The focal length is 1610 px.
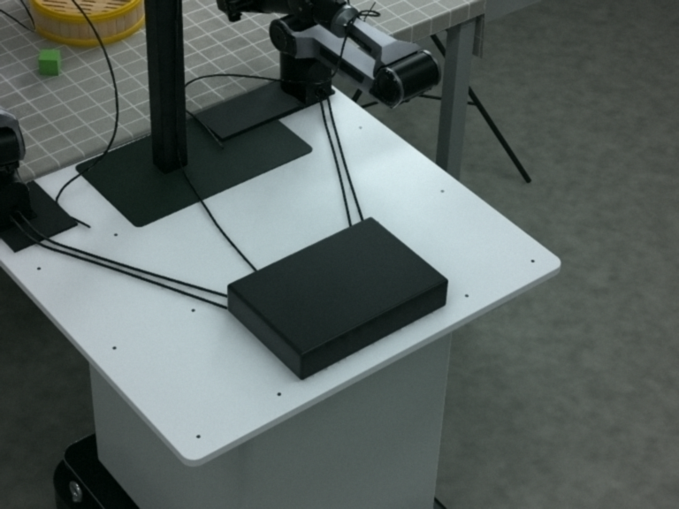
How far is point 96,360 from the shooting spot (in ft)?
7.75

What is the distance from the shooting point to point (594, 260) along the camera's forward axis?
372.1 cm

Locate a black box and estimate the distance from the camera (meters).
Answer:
[335,299], 2.400 meters

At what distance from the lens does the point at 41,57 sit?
9.456 feet

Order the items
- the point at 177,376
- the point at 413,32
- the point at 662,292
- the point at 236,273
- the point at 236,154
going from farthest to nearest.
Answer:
the point at 662,292
the point at 413,32
the point at 236,154
the point at 236,273
the point at 177,376

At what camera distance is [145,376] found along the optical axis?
234.3cm

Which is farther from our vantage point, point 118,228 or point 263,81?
point 263,81

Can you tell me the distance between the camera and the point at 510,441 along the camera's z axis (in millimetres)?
3281

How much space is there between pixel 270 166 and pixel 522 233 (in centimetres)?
44.4

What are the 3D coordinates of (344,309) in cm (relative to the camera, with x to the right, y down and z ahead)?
(0.7, 8.2, 238.3)

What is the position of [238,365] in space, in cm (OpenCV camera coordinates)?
(-14.8, 16.3, 236.6)

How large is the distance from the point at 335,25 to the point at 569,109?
1.61 meters

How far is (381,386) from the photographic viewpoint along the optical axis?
2.55m

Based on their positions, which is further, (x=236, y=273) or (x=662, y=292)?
(x=662, y=292)

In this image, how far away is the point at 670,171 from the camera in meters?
3.98

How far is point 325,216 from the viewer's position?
263.5 cm

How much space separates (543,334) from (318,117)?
93.3cm

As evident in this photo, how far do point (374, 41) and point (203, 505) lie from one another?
80.9 cm

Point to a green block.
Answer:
(46, 56)
